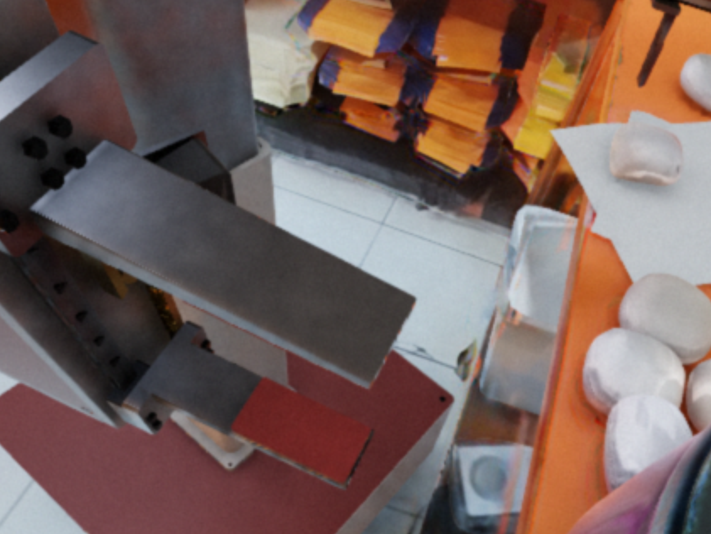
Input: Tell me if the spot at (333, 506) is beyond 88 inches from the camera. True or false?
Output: false
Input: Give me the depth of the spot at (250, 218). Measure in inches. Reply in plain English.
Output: The spot at (250, 218) sits about 5.0 inches away.
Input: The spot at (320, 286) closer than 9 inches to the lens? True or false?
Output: true
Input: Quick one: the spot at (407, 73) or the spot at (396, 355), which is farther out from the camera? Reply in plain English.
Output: The spot at (407, 73) is the more distant one.
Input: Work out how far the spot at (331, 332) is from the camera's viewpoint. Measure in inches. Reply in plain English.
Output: Looks like 4.5 inches.
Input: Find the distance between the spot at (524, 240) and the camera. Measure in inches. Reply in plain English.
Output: It's 48.5 inches away.
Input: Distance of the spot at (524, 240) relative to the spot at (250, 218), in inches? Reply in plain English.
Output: Approximately 46.2 inches.
